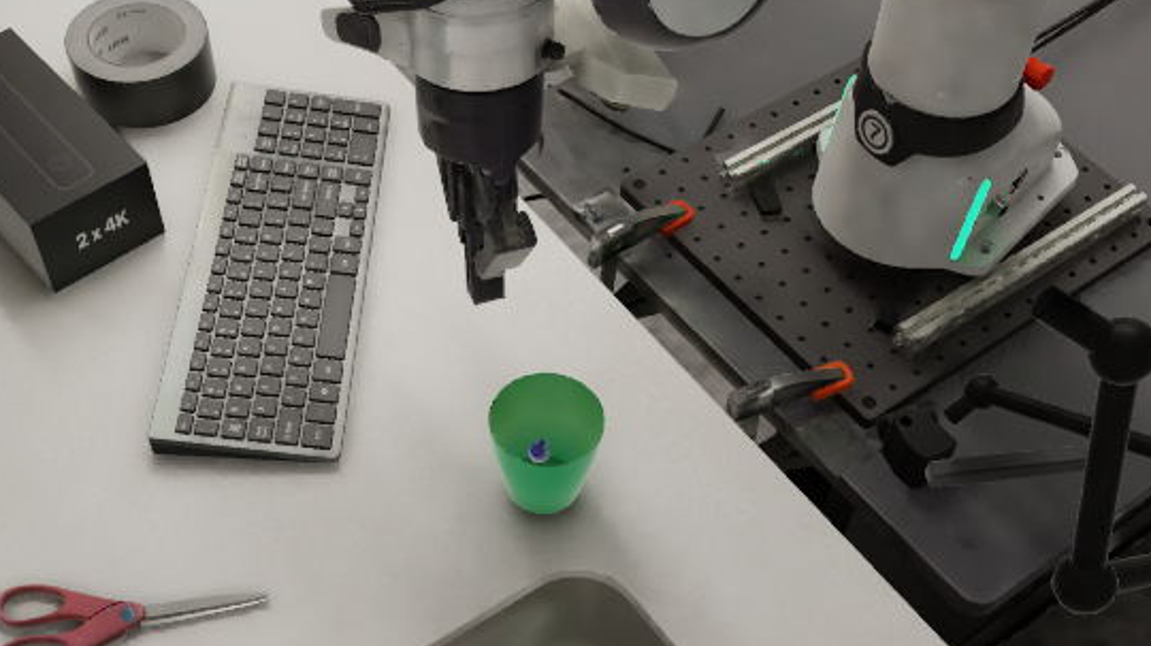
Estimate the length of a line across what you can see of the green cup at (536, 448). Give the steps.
Real span ≈ 9.6 cm
Opposite edges: (518, 505), (561, 375)
Apparent span = sqrt((561 - 518)^2 + (505 - 375)^2) = 137 px
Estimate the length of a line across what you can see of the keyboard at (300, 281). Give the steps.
Real span ≈ 13.4 cm
Opposite edges: (187, 265), (363, 291)
Apparent span = sqrt((363 - 187)^2 + (291 - 265)^2) = 178 px
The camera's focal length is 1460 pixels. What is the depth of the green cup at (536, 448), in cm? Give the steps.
Distance from the camera = focal length * real span / apparent span = 1460 * 9.6 / 137 = 102.3 cm
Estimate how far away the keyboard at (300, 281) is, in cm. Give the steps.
Distance from the camera = focal length * real span / apparent span = 1460 * 13.4 / 178 = 109.9 cm
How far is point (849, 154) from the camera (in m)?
1.121
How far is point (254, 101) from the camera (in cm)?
121.4
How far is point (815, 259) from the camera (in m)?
1.186
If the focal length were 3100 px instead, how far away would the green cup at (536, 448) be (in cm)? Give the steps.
Distance from the camera = focal length * real span / apparent span = 3100 * 9.6 / 137 = 217.2 cm
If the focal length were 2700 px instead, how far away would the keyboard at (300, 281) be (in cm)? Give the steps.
Distance from the camera = focal length * real span / apparent span = 2700 * 13.4 / 178 = 203.3 cm
